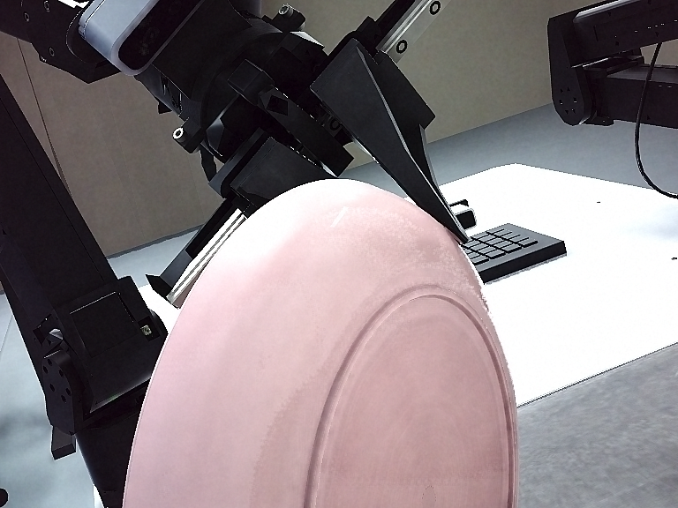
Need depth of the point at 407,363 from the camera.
266 millimetres.
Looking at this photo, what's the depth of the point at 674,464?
529 millimetres.
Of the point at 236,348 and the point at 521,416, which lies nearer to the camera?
The point at 236,348.
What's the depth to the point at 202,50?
363 millimetres.
